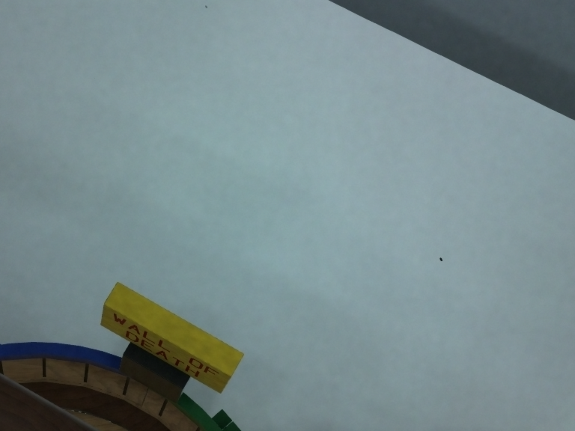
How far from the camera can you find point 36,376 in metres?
0.581

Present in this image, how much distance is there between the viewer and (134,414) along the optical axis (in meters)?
0.598

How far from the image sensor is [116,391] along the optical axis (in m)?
0.584

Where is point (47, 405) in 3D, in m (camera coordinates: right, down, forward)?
(-0.083, 0.066, 0.465)

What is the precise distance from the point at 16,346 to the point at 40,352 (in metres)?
0.010

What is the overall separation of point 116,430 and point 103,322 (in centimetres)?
10.8

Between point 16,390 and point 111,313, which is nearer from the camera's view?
point 16,390

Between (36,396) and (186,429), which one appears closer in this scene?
(36,396)

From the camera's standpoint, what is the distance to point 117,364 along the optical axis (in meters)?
0.543

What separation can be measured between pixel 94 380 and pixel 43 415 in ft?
0.386

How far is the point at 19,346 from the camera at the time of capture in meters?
0.539

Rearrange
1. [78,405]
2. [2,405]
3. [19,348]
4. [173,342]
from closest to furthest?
[2,405] → [173,342] → [19,348] → [78,405]

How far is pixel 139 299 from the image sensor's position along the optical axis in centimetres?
49.4

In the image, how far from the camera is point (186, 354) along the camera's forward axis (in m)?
0.494

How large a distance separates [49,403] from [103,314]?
4.9 centimetres

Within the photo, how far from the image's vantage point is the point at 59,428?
0.457m

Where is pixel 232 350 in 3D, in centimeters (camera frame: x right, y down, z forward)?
(-2.0, 5.0, 49.3)
